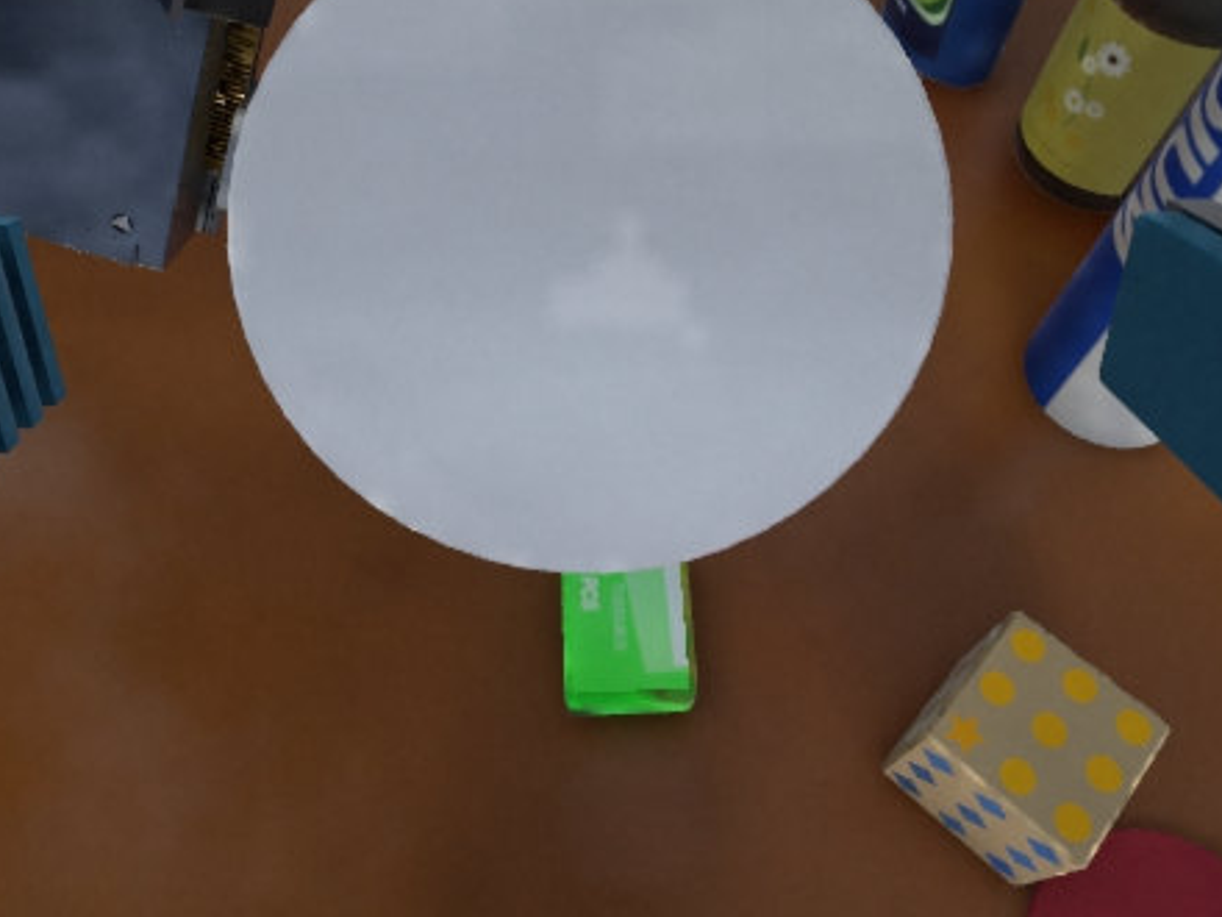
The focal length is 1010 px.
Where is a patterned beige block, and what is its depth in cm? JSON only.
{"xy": [1003, 754], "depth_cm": 30.2}
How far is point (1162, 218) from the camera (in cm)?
8.1
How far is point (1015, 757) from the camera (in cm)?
30.2
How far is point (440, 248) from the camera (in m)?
0.096
